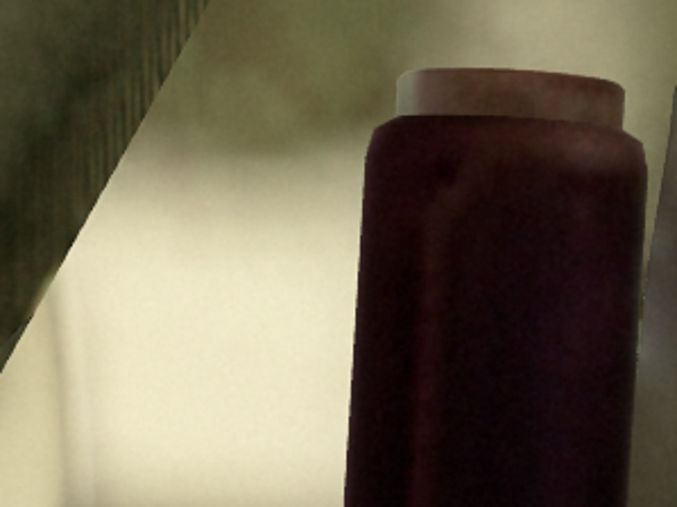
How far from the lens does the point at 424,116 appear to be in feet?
0.28

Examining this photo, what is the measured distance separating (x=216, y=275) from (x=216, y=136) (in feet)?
0.05

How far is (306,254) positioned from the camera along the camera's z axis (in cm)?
15.4

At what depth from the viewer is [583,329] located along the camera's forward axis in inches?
3.24

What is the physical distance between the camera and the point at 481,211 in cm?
8.1

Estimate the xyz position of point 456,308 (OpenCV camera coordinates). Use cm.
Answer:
(0.7, 0.4, 8.2)

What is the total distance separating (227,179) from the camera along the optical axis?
153mm

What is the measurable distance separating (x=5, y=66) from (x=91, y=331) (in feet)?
0.30

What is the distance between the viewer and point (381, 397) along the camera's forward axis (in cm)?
8.6

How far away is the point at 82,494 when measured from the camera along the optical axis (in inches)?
6.45

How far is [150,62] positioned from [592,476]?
0.04m

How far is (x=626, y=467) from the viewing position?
87 millimetres

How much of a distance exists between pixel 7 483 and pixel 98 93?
0.08m

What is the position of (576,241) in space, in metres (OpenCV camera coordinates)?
(0.015, -0.001, 0.082)

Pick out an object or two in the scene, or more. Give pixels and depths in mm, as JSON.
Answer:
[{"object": "purple thread spool", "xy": [512, 166], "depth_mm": 81}]
